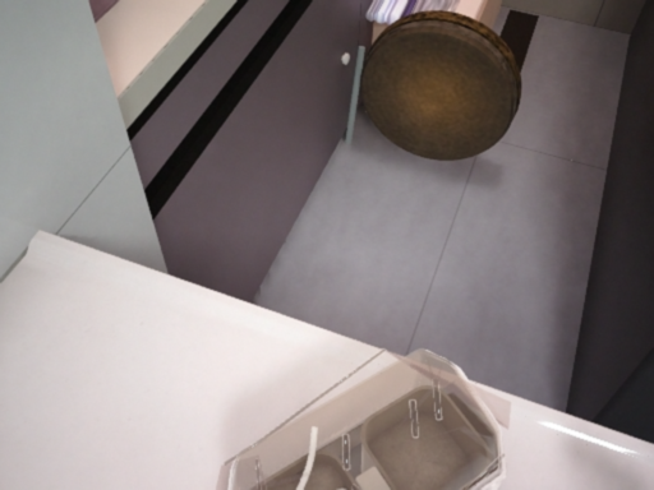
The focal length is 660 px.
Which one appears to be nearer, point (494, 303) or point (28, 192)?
point (28, 192)

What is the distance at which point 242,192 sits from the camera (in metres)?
1.225

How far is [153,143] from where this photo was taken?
2.834 ft

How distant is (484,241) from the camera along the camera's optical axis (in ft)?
5.473

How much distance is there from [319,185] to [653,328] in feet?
3.241

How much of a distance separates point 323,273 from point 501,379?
0.477 meters

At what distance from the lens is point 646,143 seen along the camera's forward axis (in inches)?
56.06

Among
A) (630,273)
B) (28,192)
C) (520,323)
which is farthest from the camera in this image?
(520,323)

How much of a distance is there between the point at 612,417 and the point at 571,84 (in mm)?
1279

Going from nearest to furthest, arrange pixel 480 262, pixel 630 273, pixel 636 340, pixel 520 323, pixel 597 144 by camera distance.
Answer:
pixel 636 340 < pixel 630 273 < pixel 520 323 < pixel 480 262 < pixel 597 144

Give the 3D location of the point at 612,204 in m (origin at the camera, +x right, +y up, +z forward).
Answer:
(0.692, 0.098, 1.592)

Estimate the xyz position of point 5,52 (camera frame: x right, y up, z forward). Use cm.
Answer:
(-24.6, 14.7, 50.4)

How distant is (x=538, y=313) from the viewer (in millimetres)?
1539

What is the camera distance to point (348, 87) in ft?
5.696

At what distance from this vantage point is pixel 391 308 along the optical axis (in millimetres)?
1539

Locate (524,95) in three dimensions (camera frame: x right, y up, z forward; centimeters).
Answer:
(61.0, 46.4, 203.1)

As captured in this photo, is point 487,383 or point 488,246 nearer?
point 487,383

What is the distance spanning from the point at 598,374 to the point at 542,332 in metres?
0.298

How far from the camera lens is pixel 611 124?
6.414 ft

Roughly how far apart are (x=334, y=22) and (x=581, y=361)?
2.972ft

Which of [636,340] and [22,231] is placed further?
[636,340]

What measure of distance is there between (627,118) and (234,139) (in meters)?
1.172

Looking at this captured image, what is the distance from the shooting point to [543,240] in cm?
167.5
